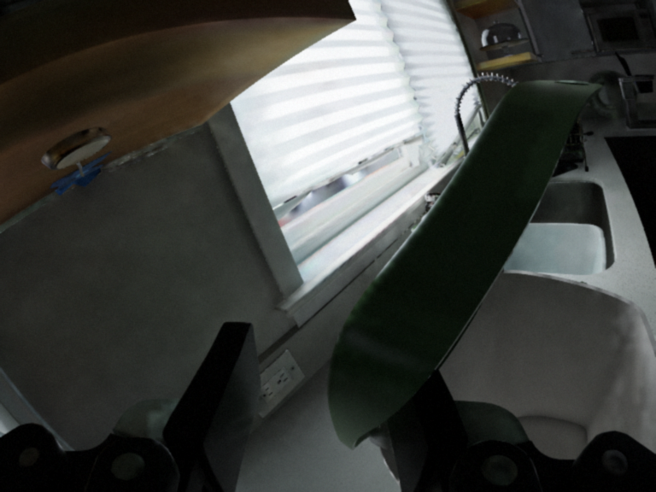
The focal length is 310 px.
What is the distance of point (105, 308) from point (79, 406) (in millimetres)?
156

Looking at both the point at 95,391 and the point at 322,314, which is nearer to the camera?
the point at 95,391

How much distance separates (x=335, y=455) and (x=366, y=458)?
0.160 ft

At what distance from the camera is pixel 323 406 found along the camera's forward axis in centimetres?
49.1

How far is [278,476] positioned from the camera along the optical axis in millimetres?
378

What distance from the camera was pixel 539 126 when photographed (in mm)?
58

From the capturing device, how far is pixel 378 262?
2.301 feet

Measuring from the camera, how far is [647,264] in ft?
1.355

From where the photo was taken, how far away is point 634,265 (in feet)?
1.431

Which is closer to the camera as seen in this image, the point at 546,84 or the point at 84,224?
the point at 546,84

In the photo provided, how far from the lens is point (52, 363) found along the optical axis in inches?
10.90

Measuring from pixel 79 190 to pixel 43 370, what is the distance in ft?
0.820

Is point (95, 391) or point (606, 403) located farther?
point (95, 391)

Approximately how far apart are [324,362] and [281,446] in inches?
7.83

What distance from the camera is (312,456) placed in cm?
39.9

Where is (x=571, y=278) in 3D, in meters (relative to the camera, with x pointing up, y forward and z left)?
(-0.068, 0.514, -0.516)

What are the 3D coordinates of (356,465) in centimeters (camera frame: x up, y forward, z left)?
(-31.2, 36.3, -4.1)
